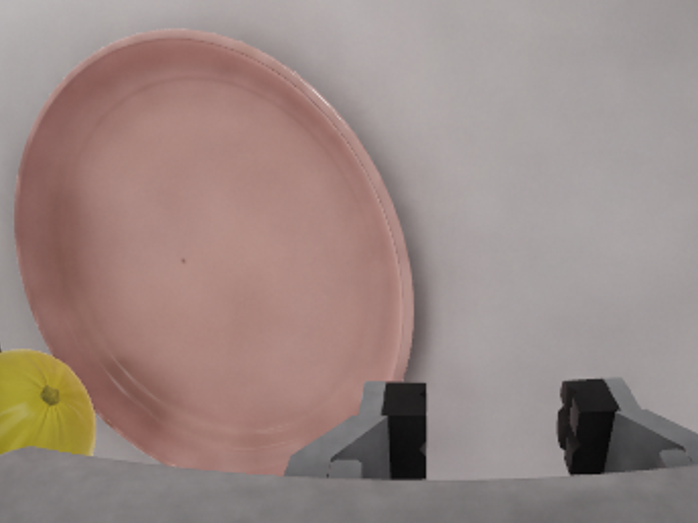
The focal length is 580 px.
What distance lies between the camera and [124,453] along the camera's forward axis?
0.309 metres

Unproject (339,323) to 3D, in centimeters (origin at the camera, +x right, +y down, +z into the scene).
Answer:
(-0.4, 2.4, 22.8)

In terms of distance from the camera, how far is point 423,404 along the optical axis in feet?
0.397

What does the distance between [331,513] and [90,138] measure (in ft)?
0.718

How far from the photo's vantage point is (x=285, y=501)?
0.080 meters

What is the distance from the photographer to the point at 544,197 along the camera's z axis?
0.628 feet

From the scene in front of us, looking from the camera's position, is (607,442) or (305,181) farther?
(305,181)

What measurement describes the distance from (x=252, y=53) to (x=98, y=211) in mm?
119

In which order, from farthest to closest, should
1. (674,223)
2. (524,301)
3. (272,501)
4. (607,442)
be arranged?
(524,301), (674,223), (607,442), (272,501)

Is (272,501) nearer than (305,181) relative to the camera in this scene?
Yes

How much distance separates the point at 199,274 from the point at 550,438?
0.163 metres

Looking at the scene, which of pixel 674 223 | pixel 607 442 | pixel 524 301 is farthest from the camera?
pixel 524 301

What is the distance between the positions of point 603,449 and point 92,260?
23.8 centimetres

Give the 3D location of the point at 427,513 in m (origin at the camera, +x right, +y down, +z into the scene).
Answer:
(0.010, 0.036, 0.076)

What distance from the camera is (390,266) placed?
8.07 inches

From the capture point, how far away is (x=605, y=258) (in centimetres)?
19.0

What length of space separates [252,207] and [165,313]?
0.072 m

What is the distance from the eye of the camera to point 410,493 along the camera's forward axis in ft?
0.264

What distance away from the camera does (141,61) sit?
211 mm

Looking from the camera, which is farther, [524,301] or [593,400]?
[524,301]

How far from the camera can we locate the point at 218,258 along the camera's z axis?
238 millimetres

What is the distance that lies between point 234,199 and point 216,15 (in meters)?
0.074

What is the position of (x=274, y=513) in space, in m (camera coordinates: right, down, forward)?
(-0.011, 0.036, 0.077)
